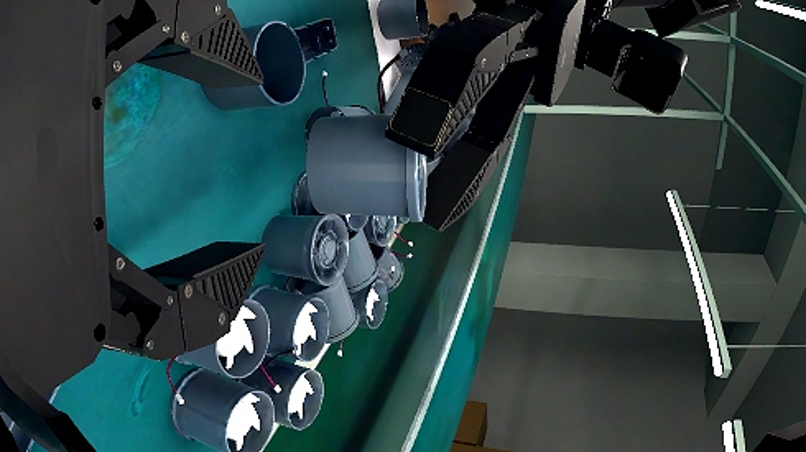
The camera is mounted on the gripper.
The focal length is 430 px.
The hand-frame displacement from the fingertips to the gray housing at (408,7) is six centimetres to the right, twenty centimetres up and thirty-three centimetres forward.
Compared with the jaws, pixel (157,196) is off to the left.
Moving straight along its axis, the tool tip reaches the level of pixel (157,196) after three centimetres.
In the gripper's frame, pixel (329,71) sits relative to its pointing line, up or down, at ten centimetres up.
